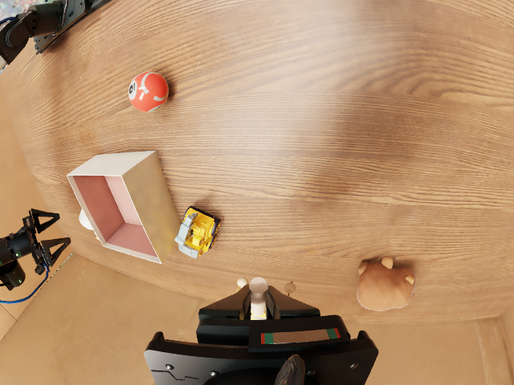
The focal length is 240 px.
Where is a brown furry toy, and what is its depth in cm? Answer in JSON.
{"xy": [389, 292], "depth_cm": 32.0}
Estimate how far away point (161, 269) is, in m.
0.616
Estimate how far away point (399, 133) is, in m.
0.265
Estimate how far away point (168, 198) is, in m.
0.432
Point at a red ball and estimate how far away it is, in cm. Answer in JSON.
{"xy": [151, 87], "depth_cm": 27.7}
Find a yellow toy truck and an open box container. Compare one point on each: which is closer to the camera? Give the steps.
Yellow toy truck: at (204, 233), depth: about 38.6 cm
Open box container: at (124, 188), depth: about 47.2 cm
Compare the depths: 38.6 < 47.2
Closer to the camera: yellow toy truck
